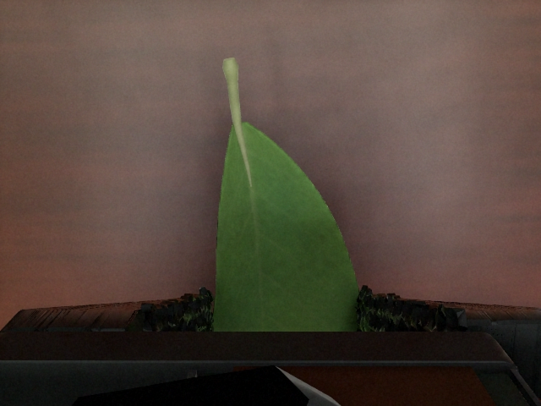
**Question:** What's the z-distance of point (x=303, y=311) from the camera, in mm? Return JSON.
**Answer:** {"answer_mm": 161}

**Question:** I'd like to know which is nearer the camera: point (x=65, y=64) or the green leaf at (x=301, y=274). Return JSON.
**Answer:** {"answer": "green leaf at (x=301, y=274)"}

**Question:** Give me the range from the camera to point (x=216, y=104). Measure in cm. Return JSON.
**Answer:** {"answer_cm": 20.4}

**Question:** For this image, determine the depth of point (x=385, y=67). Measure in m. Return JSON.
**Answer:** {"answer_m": 0.201}

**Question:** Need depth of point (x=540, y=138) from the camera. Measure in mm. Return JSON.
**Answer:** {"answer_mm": 206}

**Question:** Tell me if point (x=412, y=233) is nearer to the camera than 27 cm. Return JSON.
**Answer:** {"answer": true}

